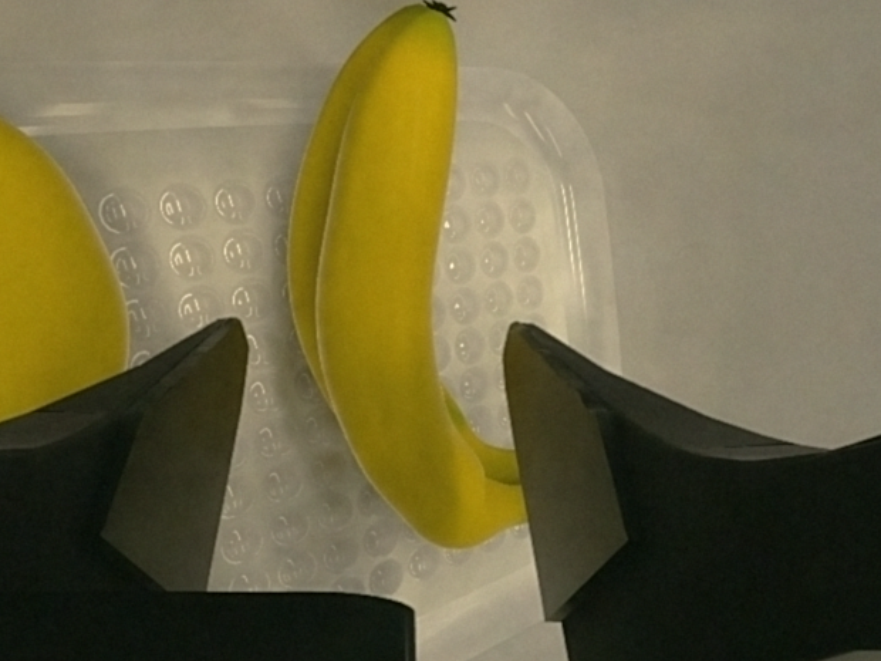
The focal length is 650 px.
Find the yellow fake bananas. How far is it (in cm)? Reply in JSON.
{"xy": [346, 223], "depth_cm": 15.7}
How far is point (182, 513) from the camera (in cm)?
10.9
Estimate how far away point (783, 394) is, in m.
0.234
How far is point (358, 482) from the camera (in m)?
0.246
